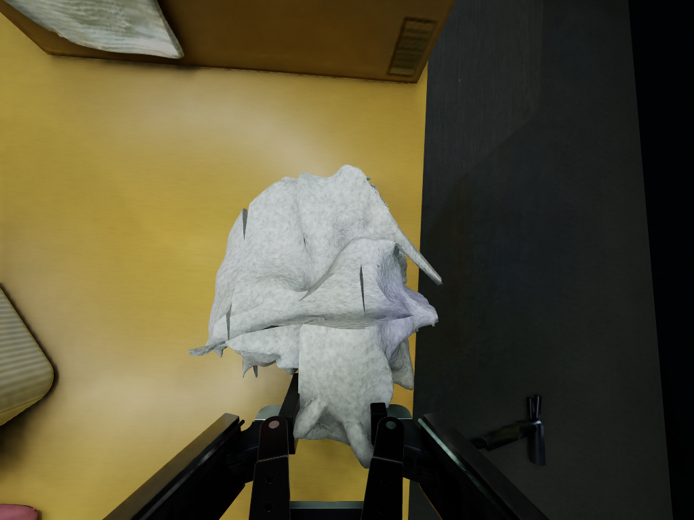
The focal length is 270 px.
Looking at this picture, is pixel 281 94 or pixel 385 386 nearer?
pixel 385 386

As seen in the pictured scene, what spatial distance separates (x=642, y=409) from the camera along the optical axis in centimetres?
111.6

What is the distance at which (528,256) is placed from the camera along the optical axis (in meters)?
1.16

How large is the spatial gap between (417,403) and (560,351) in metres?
0.65

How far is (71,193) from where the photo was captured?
0.31 meters

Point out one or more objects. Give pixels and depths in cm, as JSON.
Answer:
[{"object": "black stand", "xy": [531, 429], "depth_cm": 100.7}, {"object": "white towel", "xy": [345, 338], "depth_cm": 13.2}]

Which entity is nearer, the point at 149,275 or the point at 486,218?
the point at 149,275

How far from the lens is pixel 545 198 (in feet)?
3.96

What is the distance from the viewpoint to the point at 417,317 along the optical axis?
0.524 ft

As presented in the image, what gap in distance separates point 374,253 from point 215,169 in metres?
0.27

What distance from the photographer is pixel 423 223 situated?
3.704 feet

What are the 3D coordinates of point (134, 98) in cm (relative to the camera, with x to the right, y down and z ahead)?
(-26.2, -19.9, 33.1)

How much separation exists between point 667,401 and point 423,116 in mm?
1636

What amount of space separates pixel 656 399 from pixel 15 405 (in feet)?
6.18

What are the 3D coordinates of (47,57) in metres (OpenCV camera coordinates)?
(-0.364, -0.246, 0.327)

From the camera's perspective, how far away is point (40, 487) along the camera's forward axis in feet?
0.87

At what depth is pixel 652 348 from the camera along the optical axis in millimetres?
1160
